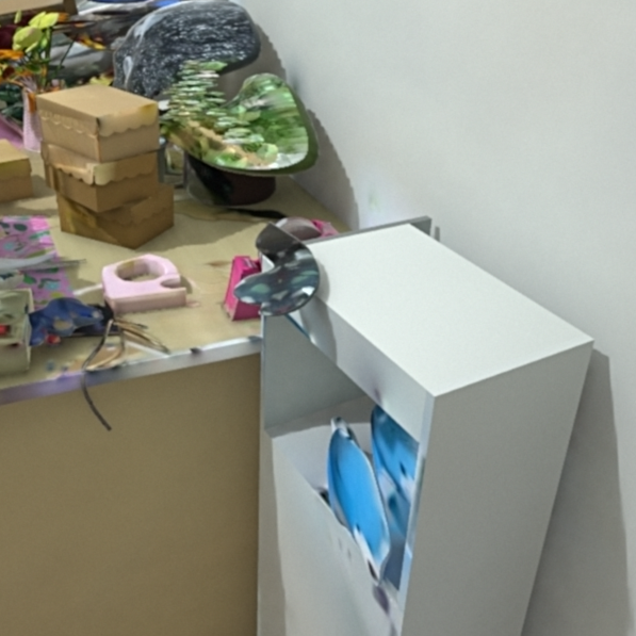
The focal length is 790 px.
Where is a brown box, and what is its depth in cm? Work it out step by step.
Pixel: (140, 173)
Edges: (44, 174), (157, 184)
Apparent span = √((157 − 44)² + (184 − 174)²) = 113 px
Real span ≈ 17.5 cm
Depth = focal length × real span / apparent span = 790 × 17.5 / 113 = 122.3 cm
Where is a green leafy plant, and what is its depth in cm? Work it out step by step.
Pixel: (274, 125)
Edges: (168, 103), (317, 139)
Apparent span = √((317 − 168)² + (139 − 103)²) = 153 px
Real span ≈ 24.7 cm
Depth = focal length × real span / apparent span = 790 × 24.7 / 153 = 127.5 cm
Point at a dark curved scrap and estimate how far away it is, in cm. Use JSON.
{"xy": [297, 291], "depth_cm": 84.9}
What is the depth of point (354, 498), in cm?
87.4
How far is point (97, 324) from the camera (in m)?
1.010
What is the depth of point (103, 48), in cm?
162.8
